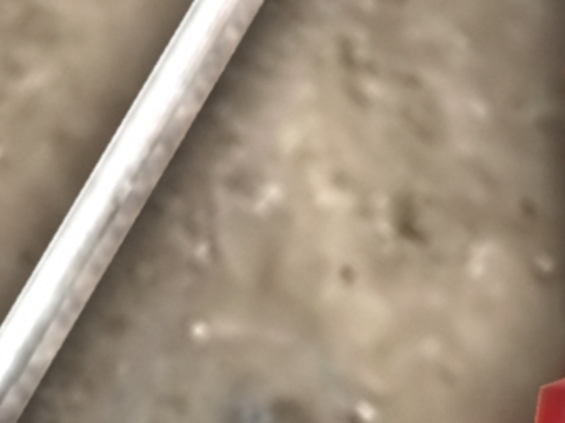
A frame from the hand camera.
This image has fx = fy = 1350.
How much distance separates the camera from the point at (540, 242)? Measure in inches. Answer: 8.7
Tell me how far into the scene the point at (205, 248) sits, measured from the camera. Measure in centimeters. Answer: 22.5
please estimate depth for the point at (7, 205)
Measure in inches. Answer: 9.0
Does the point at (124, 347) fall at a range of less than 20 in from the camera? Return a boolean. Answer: true
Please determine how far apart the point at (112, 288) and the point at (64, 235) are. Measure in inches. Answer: 0.7
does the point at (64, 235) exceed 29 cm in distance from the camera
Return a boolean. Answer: false
